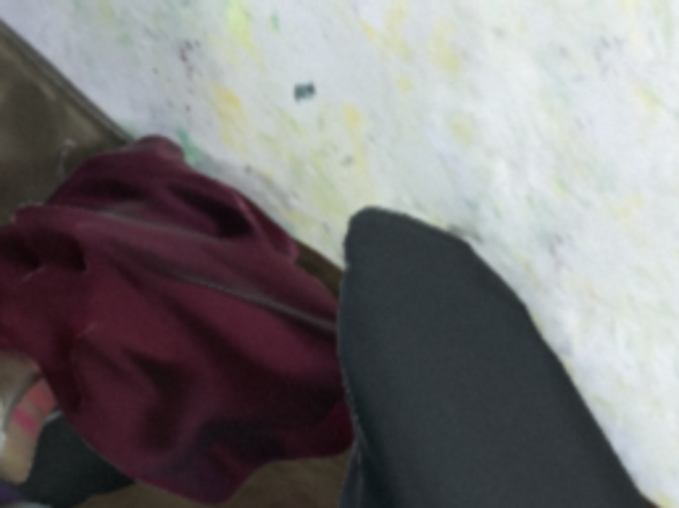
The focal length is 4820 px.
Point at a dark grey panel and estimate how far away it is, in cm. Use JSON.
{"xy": [443, 359], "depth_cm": 238.1}
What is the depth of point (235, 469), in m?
2.44
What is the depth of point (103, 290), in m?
2.43
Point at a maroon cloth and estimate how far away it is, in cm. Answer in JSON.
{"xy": [222, 356], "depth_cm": 244.7}
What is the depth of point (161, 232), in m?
2.47
